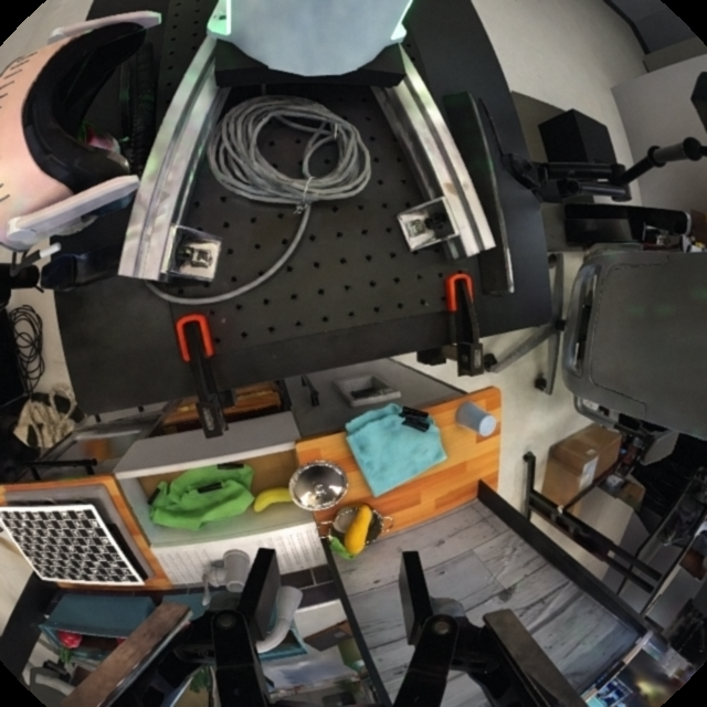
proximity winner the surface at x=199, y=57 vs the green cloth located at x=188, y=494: The surface at x=199, y=57
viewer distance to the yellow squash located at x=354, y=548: 19 inches
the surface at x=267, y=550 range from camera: 5 inches
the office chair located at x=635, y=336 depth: 24 inches
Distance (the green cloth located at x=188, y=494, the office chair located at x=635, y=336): 42 inches
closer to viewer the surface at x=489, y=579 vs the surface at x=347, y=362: The surface at x=347, y=362
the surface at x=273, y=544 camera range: 20 inches
